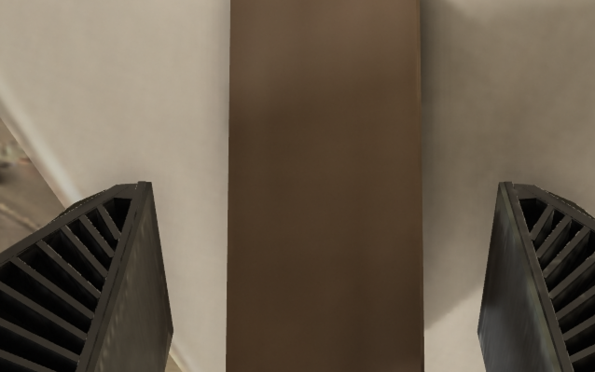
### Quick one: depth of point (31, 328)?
Roughly 9.7 cm.

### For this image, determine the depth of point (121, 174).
Around 13.4 cm.

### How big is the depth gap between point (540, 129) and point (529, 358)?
Something like 3.1 cm.

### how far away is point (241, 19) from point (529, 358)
Estimated: 5.4 cm.

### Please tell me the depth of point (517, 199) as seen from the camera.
Its depth is about 11.0 cm.

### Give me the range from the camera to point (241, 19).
The depth is 11.3 cm.

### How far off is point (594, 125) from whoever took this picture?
The camera is 12.7 cm from point (594, 125).

